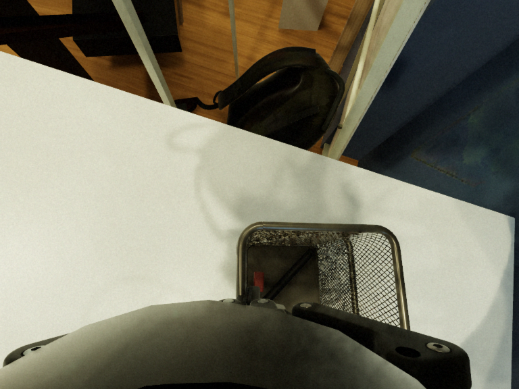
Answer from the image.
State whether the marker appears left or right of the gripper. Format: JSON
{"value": "right"}
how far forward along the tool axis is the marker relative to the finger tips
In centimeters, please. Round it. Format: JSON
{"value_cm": 8}
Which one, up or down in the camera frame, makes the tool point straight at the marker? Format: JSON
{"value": "up"}
